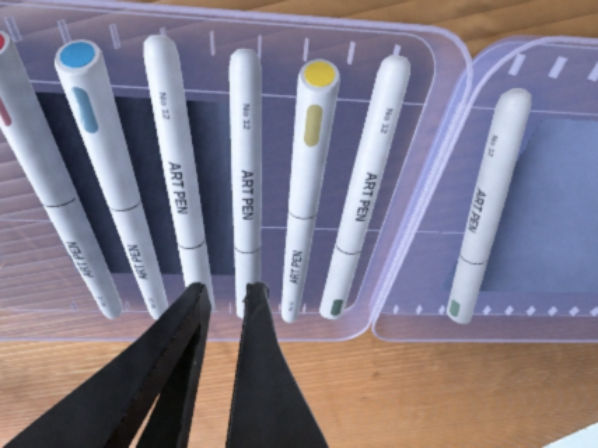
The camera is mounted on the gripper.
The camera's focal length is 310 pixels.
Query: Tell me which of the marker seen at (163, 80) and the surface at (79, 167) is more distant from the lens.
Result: The surface at (79, 167) is further.
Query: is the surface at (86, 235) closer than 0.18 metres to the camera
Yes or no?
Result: yes
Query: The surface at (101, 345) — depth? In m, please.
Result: About 0.200 metres from the camera.
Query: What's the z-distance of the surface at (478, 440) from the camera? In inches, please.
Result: Somewhere near 14.8 inches.
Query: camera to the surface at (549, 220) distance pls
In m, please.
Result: Its depth is about 0.154 metres.
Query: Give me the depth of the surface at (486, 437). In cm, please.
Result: Roughly 37.1 centimetres from the viewpoint.
